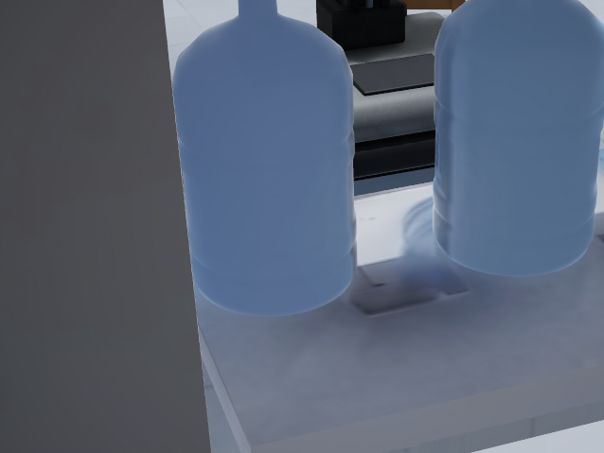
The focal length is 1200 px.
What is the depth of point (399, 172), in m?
2.412
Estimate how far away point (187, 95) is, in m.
1.697
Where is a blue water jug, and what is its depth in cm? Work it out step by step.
Pixel: (490, 120)
Edge pixels: (435, 136), (600, 139)
Size in the image = sqrt((600 - 435)^2 + (139 - 136)^2) = 165 px
Real size: about 25.6 cm
Distance = focal length * real size / size in the image = 1200 * 25.6 / 165 = 186.2 cm
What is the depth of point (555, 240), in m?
1.903
